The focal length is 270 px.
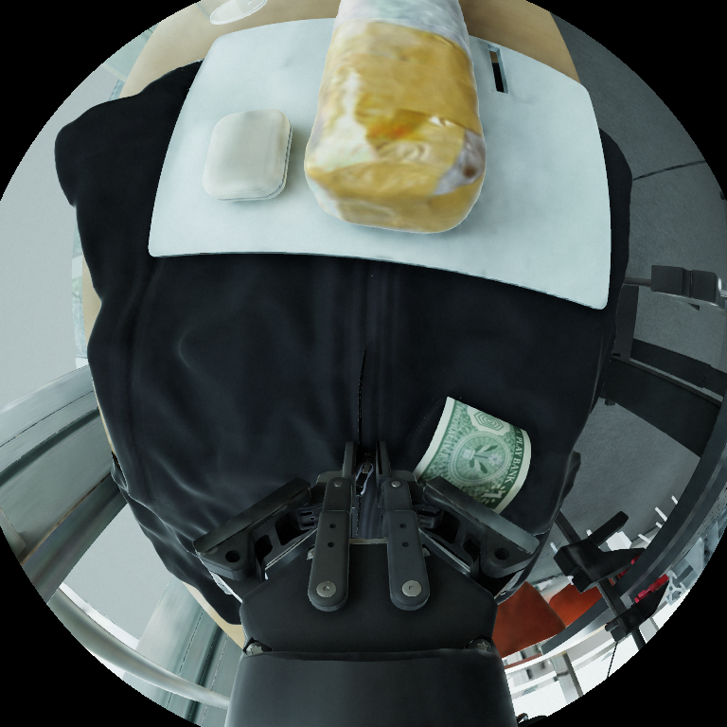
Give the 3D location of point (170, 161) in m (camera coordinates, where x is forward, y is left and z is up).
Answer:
(0.110, 0.123, 0.129)

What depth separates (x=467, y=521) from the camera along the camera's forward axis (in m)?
0.093

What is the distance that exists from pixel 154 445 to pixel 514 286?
256 millimetres

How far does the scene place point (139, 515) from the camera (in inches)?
8.26

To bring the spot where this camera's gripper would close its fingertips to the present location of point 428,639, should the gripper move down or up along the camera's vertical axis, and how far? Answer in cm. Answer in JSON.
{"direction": "down", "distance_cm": 2.1}

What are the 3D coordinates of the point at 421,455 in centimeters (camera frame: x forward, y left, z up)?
(16.6, -3.7, -5.9)

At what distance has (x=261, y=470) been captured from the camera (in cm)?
15.9

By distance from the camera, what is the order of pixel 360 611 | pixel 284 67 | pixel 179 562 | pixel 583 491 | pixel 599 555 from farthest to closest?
pixel 583 491, pixel 179 562, pixel 599 555, pixel 284 67, pixel 360 611

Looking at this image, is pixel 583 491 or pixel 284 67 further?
pixel 583 491

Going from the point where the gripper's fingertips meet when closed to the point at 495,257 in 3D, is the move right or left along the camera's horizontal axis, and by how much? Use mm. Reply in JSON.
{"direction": "right", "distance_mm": 68}

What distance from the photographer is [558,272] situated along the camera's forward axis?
127 mm

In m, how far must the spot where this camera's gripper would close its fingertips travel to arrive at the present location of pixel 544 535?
0.233

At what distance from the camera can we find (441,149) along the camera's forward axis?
2.43 inches

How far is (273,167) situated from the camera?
0.099 meters

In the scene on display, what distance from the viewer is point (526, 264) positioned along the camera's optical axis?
4.99 inches

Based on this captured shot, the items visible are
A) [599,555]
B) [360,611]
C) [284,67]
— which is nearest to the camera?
[360,611]

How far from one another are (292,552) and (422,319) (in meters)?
0.201

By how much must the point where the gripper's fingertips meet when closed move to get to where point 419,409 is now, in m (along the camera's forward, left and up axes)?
(0.004, -0.034, 0.028)

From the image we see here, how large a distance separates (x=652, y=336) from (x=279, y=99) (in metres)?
1.746

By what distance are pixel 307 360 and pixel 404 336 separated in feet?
0.187

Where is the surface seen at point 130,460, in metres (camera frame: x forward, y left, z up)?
(0.145, 0.177, -0.073)

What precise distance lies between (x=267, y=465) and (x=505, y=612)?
1.409 meters

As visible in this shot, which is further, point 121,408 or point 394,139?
point 121,408

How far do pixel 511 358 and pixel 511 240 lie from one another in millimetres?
69

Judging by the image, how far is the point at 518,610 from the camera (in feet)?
2.456

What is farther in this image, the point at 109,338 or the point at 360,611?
the point at 109,338

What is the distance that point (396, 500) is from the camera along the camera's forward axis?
0.106 meters
